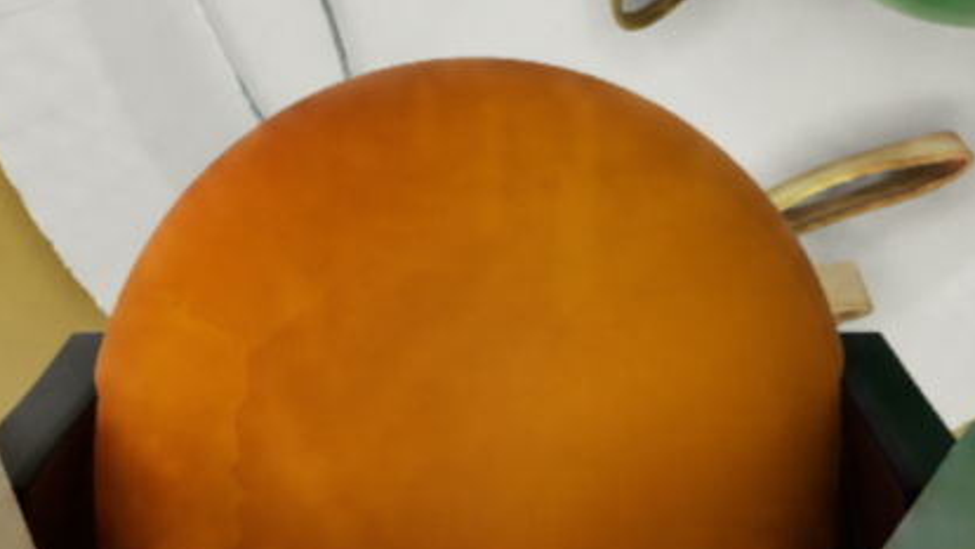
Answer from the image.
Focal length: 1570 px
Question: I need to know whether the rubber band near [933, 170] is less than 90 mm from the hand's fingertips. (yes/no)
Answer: No.

